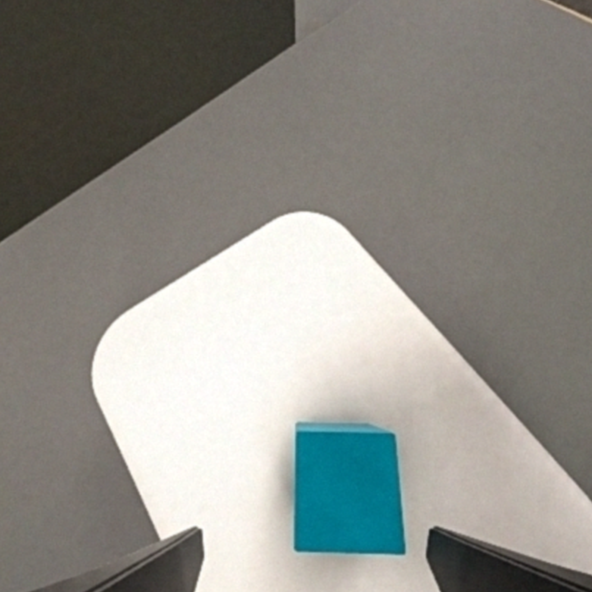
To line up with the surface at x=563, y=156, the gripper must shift right.
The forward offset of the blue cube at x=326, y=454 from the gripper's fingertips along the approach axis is twenty-six millimetres.
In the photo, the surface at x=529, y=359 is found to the right of the gripper.
